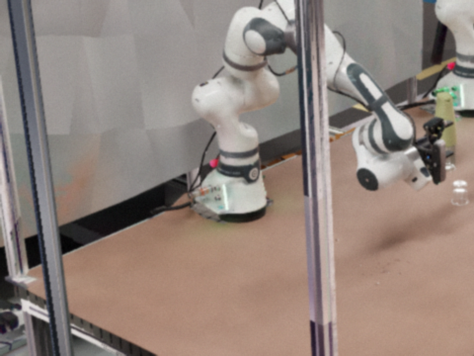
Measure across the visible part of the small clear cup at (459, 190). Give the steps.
Actual size ≈ 7.3 cm
Edges: (459, 179), (459, 205)
Apparent size = 205 − 179 = 26 px
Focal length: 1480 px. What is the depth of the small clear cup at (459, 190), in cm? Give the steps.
Distance = focal length × actual size / apparent size = 1480 × 7.3 / 26 = 415.5 cm
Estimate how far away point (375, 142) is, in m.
3.82
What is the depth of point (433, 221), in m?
4.17
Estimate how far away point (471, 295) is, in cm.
374.3
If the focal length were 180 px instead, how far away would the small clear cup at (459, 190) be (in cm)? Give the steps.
Distance = focal length × actual size / apparent size = 180 × 7.3 / 26 = 50.5 cm
